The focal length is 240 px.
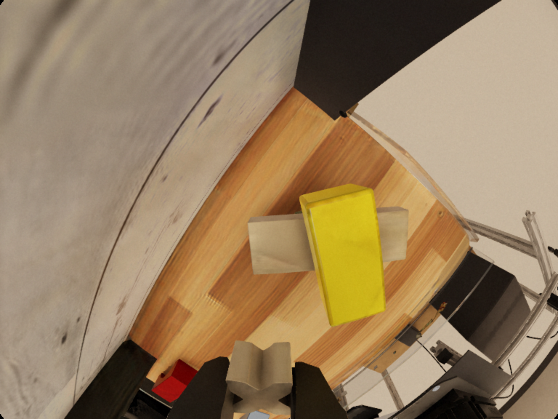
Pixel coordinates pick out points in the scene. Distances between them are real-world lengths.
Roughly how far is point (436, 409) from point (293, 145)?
37.3 centimetres

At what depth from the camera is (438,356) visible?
0.773ft

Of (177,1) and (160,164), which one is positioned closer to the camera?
(177,1)

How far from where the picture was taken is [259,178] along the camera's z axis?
0.189 meters

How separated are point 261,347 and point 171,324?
0.099 meters

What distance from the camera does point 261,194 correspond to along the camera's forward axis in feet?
0.627

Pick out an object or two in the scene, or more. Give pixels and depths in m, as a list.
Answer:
- yellow block [343, 236]: 0.092 m
- beige block [259, 374]: 0.078 m

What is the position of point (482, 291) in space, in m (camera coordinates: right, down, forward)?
(0.418, 0.168, 0.342)

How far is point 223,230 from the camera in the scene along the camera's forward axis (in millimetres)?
197

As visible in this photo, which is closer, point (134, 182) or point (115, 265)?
point (134, 182)

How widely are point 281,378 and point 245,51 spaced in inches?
4.45

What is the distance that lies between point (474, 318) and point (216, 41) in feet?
1.806

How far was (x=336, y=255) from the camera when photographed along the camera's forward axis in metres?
0.093

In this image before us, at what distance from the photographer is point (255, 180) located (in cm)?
18.9

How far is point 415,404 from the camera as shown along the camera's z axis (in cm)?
19.9

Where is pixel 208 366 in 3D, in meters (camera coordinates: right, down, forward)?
(-0.028, 0.064, 0.079)

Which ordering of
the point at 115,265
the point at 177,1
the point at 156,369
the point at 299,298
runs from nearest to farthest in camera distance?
1. the point at 177,1
2. the point at 115,265
3. the point at 299,298
4. the point at 156,369

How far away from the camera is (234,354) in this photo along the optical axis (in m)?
0.084
